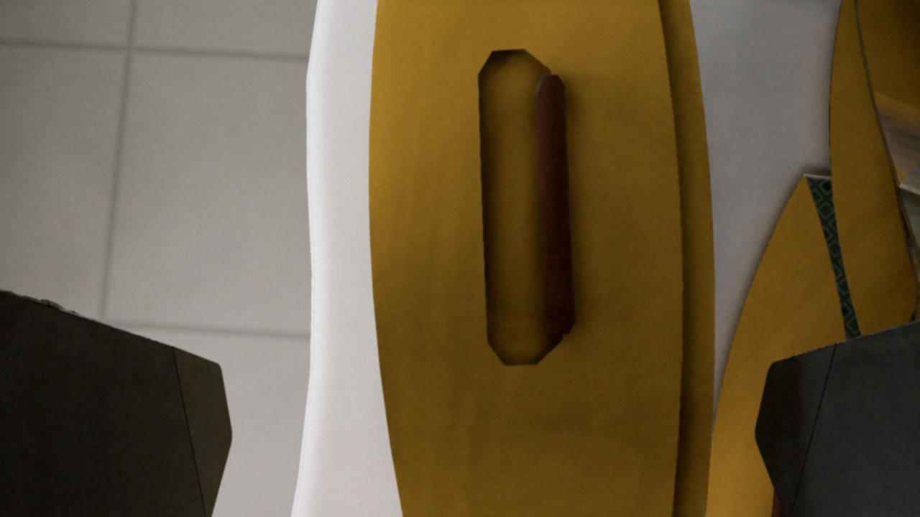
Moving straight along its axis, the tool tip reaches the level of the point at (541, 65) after 0.011 meters.
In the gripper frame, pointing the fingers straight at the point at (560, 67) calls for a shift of 0.007 meters to the right and 0.031 meters up.
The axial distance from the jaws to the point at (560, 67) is 0.008 meters.
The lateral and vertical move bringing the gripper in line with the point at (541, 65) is 0.005 meters to the right and 0.031 meters up.
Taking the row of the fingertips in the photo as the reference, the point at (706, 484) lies below it.
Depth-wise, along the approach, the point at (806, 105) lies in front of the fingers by 0.134 meters.
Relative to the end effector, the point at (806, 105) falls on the right.
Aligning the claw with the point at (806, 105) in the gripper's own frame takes 0.084 meters to the right and 0.019 meters down.
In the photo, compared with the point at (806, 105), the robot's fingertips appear lower.
